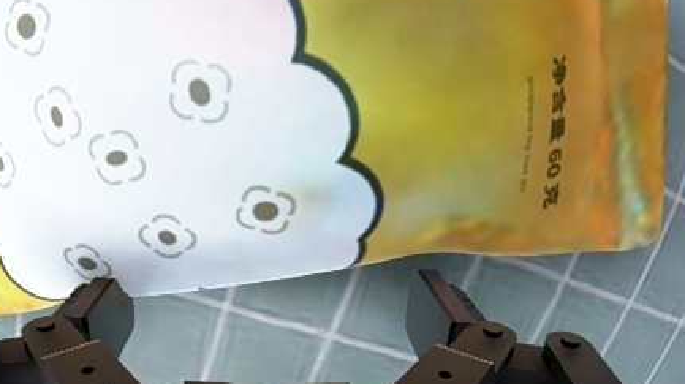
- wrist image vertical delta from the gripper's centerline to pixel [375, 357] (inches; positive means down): 1.3
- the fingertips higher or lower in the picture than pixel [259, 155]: lower
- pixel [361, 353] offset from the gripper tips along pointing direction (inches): 0.5
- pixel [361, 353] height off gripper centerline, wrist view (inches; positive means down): 1.2
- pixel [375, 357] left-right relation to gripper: right
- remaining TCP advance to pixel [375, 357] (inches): 0.5
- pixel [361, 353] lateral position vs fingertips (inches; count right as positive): 1.3
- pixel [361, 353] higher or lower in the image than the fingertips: lower
